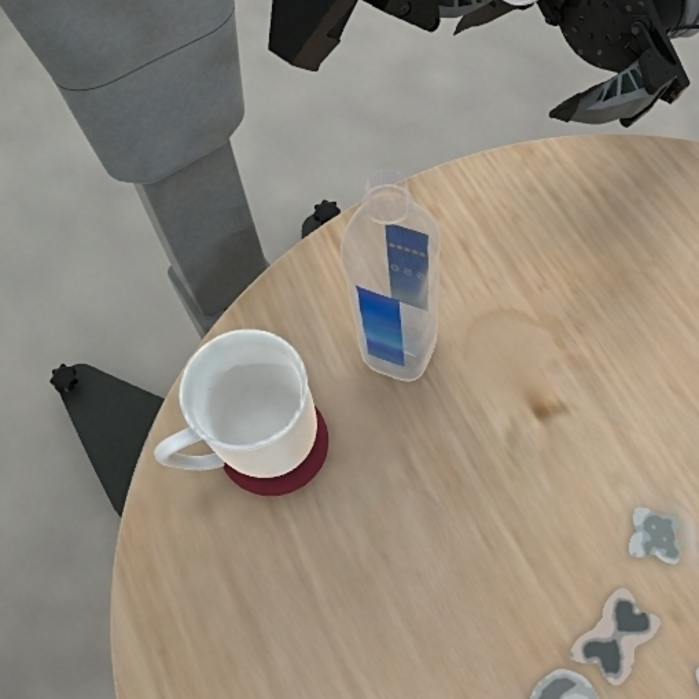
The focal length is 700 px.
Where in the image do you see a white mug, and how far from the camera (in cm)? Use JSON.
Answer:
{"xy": [258, 419], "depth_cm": 57.9}

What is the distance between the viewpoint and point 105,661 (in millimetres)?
1244

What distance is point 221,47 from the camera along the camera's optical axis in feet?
1.77

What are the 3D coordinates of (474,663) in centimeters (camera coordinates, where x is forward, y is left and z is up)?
(47.9, -8.2, -23.5)

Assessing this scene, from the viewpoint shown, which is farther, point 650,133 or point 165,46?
point 650,133

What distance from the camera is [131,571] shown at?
1.762 ft

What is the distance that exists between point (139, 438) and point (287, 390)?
940 mm

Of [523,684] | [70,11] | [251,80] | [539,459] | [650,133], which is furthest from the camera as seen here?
[251,80]

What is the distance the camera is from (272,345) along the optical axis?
0.51 m

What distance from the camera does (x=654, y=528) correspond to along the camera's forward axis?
505 millimetres

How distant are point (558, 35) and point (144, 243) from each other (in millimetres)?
1420

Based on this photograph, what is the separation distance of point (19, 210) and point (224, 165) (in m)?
1.41

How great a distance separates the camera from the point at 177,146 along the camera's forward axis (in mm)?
597

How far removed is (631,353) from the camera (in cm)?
58.2

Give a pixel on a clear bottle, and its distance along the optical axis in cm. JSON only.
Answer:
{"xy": [386, 267], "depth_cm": 44.3}

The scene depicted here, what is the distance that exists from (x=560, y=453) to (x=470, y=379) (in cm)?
10.0

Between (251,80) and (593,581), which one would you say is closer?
(593,581)

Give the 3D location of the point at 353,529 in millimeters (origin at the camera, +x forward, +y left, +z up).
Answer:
(539, 0, -141)

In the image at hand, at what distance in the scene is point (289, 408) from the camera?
22.69 inches
